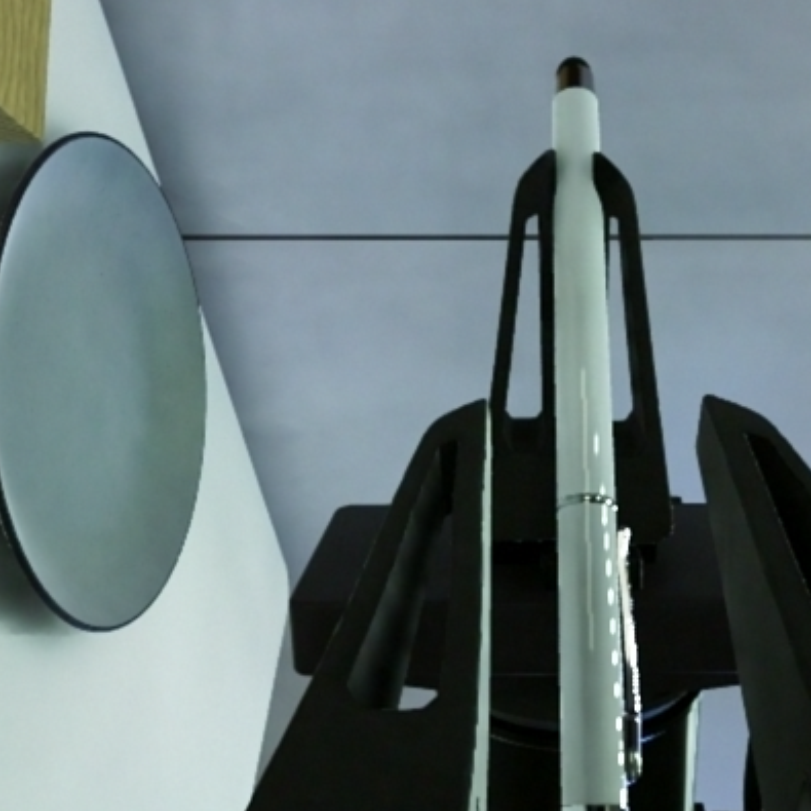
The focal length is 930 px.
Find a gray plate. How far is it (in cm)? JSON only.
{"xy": [101, 341], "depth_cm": 44.8}
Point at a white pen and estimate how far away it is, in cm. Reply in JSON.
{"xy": [584, 378], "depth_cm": 15.0}
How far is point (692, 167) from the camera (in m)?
0.535
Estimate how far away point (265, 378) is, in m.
0.652
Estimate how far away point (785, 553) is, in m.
0.092
